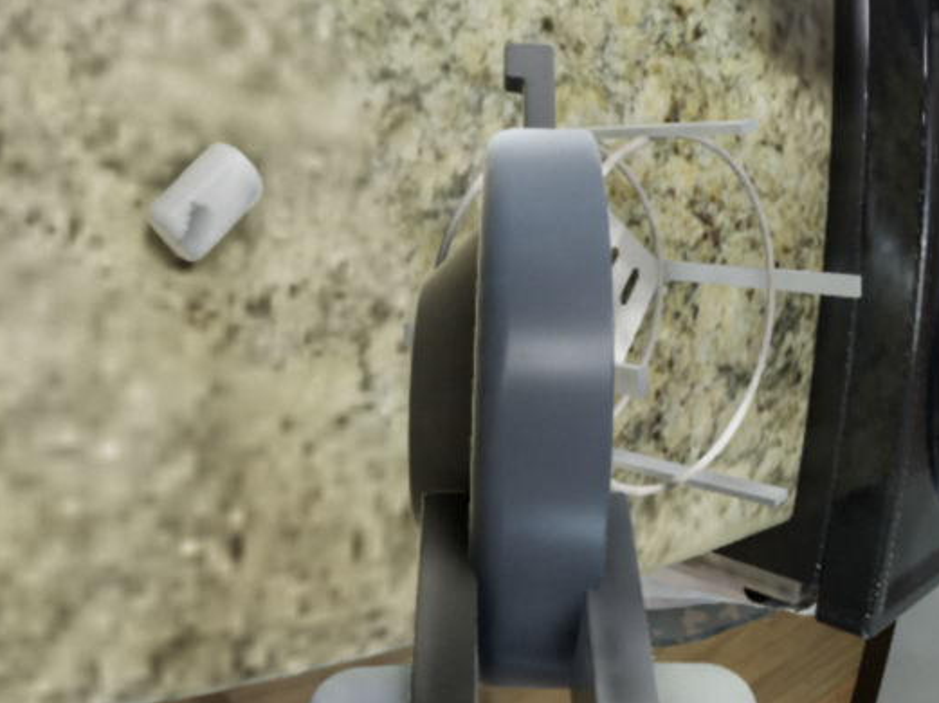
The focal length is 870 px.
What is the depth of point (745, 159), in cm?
40.0
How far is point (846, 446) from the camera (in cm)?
44.8
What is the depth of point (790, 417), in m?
0.451
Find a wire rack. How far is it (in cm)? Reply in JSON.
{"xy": [647, 265], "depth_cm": 33.9}
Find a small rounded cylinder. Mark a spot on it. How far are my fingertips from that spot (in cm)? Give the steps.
Where the fingertips would meet: at (522, 531), depth ≈ 11.7 cm
Small rounded cylinder: at (188, 224), depth ≈ 21.7 cm
Ahead = object depth - fingertip depth = 21.7 - 11.7 = 10.0 cm
Right of the fingertips ≈ -8.1 cm
Down from the fingertips ≈ -4.9 cm
Distance = √(ahead² + right² + down²) = √(10.0² + (-8.1)² + (-4.9)²) = 13.8 cm
